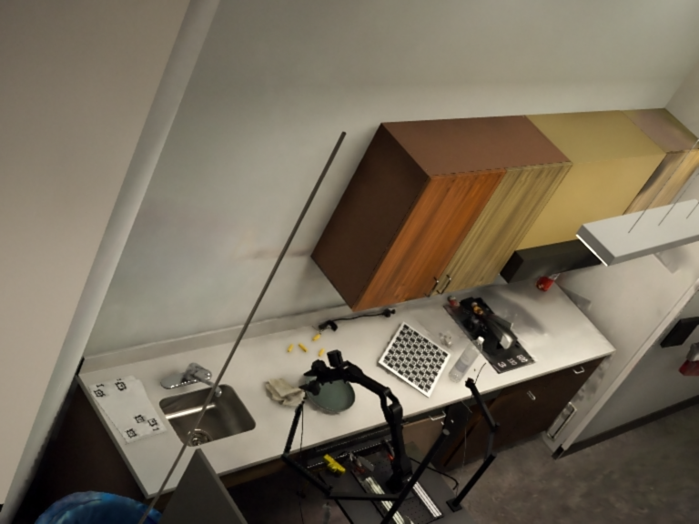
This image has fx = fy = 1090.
**What is the depth value of pixel column 204, row 51?**
approx. 355 centimetres

**What's the depth of the checkerboard calibration board located at column 415, row 350 in this frame?**
approx. 546 centimetres

**Depth estimate for the wooden cabinet door located at column 436, row 216, please.**
approx. 449 centimetres

**hey which is further back, the water bottle located at column 471, row 348 or the paper located at column 124, row 396**
the water bottle

**Could you estimate how far the beige cloth located at column 291, row 396 is from the camera?**
approx. 483 centimetres

**Distance of the wall cupboard located at column 400, row 165 from the lens?**
approx. 436 centimetres

**Am I right that pixel column 201, row 323 is closer to the camera than pixel column 212, row 126, or not? Return a boolean.**
false

